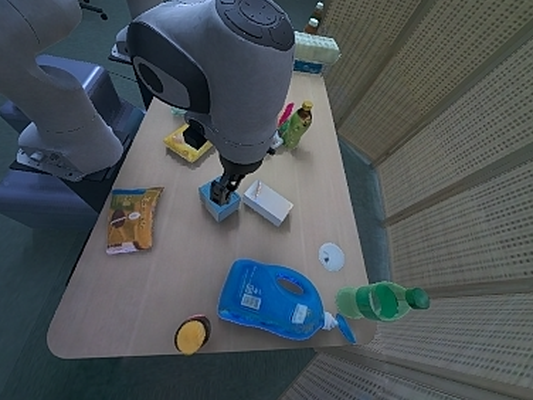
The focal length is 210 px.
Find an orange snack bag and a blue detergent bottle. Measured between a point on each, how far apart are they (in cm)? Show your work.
Orange snack bag: at (129, 234), depth ≈ 48.5 cm
Blue detergent bottle: at (268, 304), depth ≈ 42.3 cm
Offset across the image ≈ 33.6 cm
Depth offset = 48.5 - 42.3 = 6.2 cm
Straight-line distance = sqrt(offset across the image^2 + depth offset^2) = sqrt(33.6^2 + 6.2^2) = 34.2 cm
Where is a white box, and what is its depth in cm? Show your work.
Position in the image: (268, 203)
Opposite edges: (248, 189), (286, 215)
Apparent size = sqrt((286 - 248)^2 + (215 - 189)^2) = 46 px
True size ≈ 12.5 cm
Depth = focal length * true size / apparent size = 210 * 12.5 / 46 = 57.1 cm
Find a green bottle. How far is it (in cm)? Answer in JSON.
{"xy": [305, 117], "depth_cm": 65.2}
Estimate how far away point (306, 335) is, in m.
0.420
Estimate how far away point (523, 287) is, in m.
0.719
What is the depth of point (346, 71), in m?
1.503
